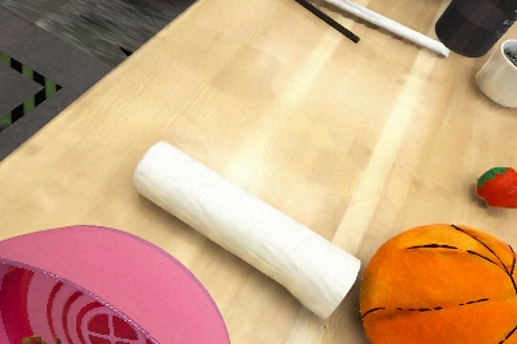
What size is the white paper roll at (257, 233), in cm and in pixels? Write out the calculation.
Real size ≈ 20.2 cm
Edges: (142, 156), (346, 293)
Apparent size = √((346 − 142)² + (293 − 156)²) = 246 px
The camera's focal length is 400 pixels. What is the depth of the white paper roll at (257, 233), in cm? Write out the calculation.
Distance from the camera = focal length × real size ÷ apparent size = 400 × 20.2 ÷ 246 = 32.8 cm
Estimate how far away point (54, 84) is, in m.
1.737
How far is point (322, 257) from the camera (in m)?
0.320
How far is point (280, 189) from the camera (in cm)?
41.5
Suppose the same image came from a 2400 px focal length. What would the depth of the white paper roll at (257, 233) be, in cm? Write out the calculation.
Distance from the camera = focal length × real size ÷ apparent size = 2400 × 20.2 ÷ 246 = 197.1 cm
